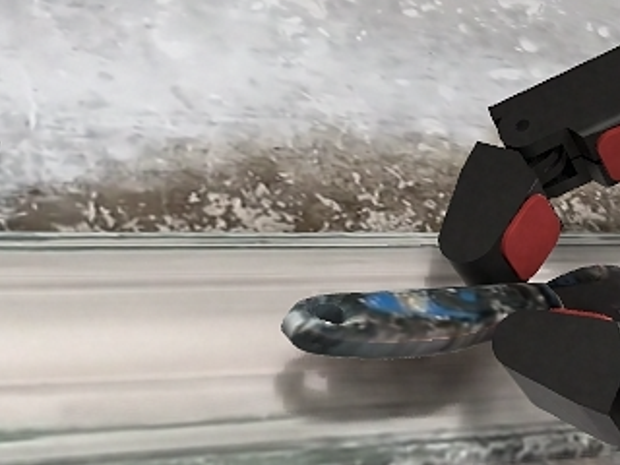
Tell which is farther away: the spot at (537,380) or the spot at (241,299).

The spot at (241,299)

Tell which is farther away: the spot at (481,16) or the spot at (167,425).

The spot at (481,16)

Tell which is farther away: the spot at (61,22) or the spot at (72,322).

The spot at (61,22)

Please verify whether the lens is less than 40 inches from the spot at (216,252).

Yes

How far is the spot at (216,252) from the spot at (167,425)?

3.5 inches

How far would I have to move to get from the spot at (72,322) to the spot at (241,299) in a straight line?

3.0 inches

